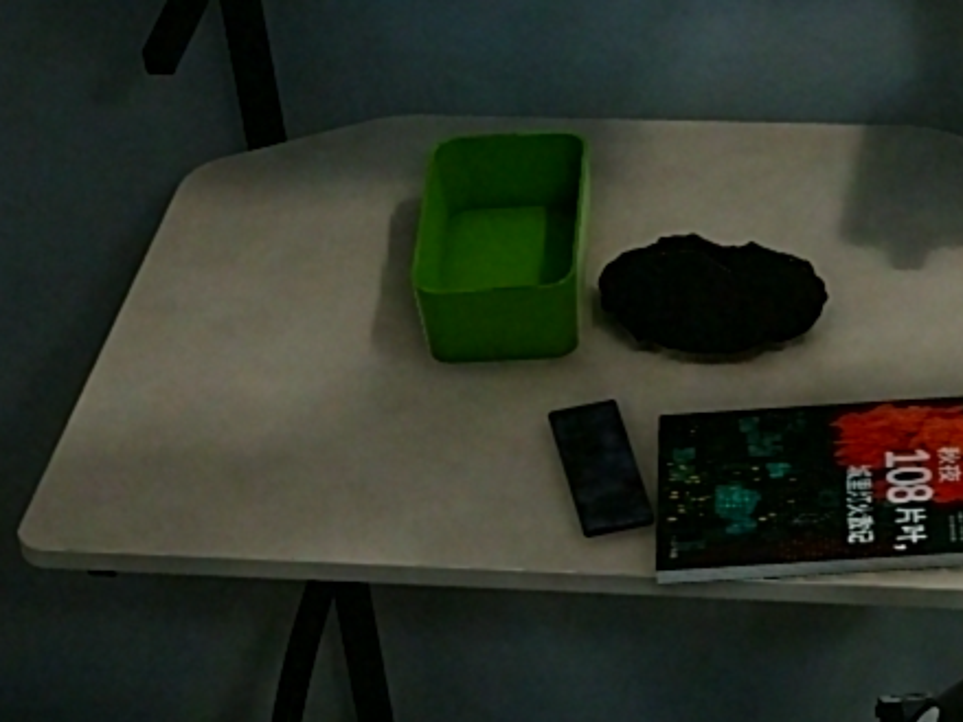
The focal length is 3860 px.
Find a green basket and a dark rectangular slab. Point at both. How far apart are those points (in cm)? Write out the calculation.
Green basket: pixel (483, 198), depth ~ 245.8 cm
Dark rectangular slab: pixel (597, 470), depth ~ 224.2 cm
Difference across the image ~ 20.2 cm
Depth difference = 245.8 - 224.2 = 21.6 cm
Distance = sqrt(difference across the image**2 + depth difference**2) = sqrt(20.2**2 + 21.6**2) = 29.6 cm
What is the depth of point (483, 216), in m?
2.457
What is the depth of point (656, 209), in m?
2.452
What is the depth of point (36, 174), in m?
2.681
